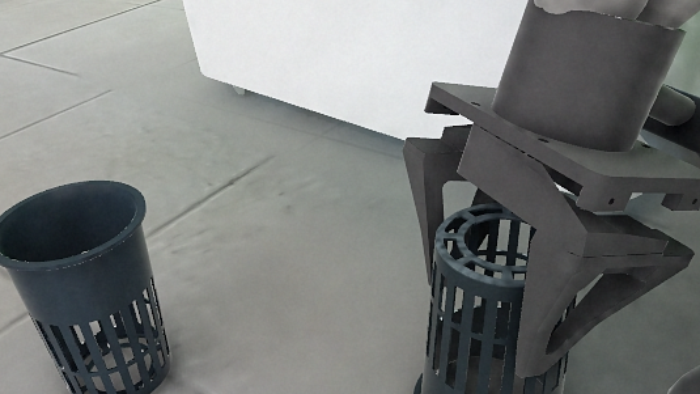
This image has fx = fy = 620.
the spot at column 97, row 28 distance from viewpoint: 102.9 cm
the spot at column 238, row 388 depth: 35.1 cm
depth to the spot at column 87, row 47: 93.8 cm
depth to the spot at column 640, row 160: 23.4 cm
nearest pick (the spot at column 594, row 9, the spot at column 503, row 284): The spot at column 594, row 9
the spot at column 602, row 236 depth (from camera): 21.1 cm
